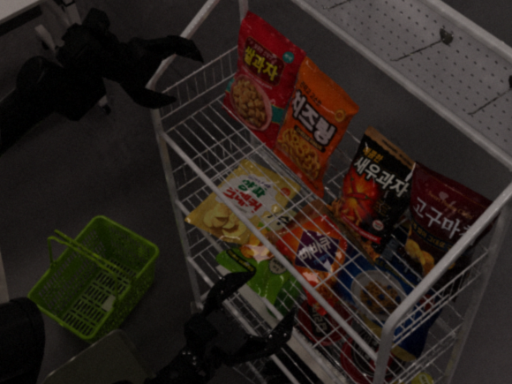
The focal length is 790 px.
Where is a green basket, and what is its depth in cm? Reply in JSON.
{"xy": [148, 276], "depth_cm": 241.2}
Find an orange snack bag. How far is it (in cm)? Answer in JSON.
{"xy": [309, 112], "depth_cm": 152.2}
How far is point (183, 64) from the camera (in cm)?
306.5
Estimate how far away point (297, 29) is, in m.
3.128
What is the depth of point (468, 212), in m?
1.306
